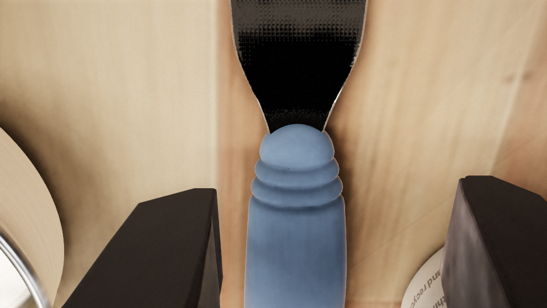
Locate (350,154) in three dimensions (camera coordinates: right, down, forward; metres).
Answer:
(0.016, 0.000, 0.128)

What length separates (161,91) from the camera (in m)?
0.119

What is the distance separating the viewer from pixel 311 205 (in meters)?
0.118

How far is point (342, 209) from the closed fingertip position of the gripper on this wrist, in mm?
18

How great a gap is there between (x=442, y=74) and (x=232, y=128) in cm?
4.3

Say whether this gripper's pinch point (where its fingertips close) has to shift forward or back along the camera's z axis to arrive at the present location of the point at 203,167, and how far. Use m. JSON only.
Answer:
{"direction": "forward", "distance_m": 0.025}

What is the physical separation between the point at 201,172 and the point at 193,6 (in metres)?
0.037

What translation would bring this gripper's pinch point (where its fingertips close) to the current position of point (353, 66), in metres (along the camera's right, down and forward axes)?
(0.005, -0.030, 0.008)

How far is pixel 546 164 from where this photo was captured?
0.131 metres

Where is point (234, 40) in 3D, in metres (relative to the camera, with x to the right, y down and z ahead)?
(-0.007, -0.021, 0.110)

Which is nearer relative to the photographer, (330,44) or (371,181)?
(330,44)

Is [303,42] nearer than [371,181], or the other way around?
[303,42]

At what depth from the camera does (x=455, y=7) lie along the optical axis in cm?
11.1

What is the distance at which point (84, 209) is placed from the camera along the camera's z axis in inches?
5.32

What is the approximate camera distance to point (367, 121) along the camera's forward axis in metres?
0.124

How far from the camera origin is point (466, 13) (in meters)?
0.111

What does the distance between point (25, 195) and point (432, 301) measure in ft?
0.293

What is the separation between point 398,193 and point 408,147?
12mm

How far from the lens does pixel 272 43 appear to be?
0.362 ft

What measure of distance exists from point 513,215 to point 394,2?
0.044 meters

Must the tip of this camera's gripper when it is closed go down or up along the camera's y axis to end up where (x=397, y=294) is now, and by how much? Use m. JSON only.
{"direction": "down", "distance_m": 0.021}

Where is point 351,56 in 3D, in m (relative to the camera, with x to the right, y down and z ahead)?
(0.014, -0.018, 0.111)

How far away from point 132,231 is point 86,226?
5.6 cm

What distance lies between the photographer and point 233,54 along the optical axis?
11.5 cm
